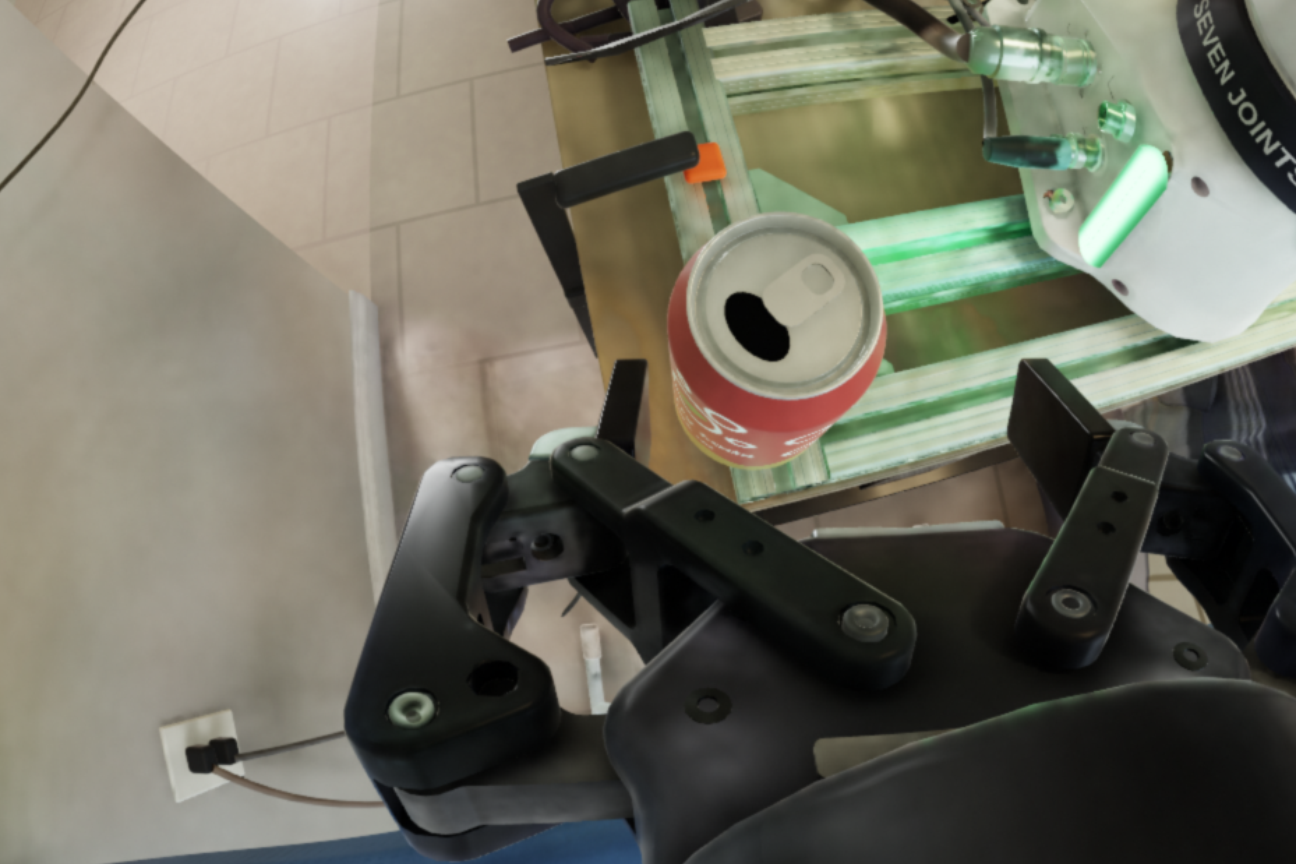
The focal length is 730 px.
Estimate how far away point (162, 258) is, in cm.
61.5
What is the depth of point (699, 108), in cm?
34.4
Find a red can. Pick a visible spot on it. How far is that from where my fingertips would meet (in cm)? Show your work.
Where the fingertips would meet: at (830, 373), depth ~ 17.3 cm
Red can: at (779, 339), depth ~ 19.2 cm
Ahead = object depth - fingertip depth = 19.2 - 17.3 = 1.9 cm
Right of the fingertips ~ -1.0 cm
Down from the fingertips ~ -0.9 cm
Distance = sqrt(ahead**2 + right**2 + down**2) = sqrt(1.9**2 + (-1.0)**2 + (-0.9)**2) = 2.3 cm
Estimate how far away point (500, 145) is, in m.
1.285
